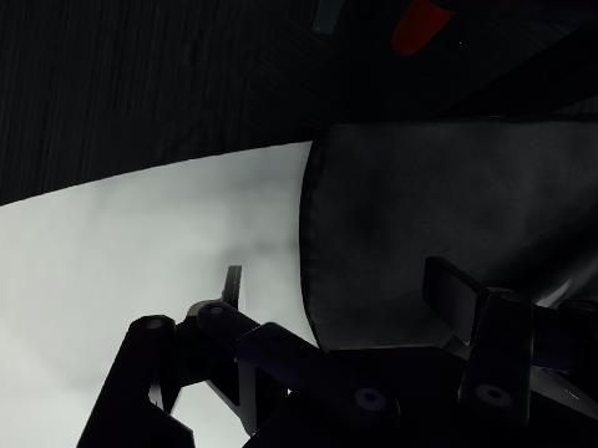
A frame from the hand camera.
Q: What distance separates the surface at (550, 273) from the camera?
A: approx. 21.6 centimeters
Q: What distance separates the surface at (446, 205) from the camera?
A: approx. 21.4 centimeters
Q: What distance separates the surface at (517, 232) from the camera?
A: approx. 22.2 centimeters
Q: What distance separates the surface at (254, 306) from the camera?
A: approx. 20.3 centimeters
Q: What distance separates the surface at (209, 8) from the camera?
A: approx. 92.7 centimeters
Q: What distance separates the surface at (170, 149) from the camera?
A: approx. 90.9 centimeters
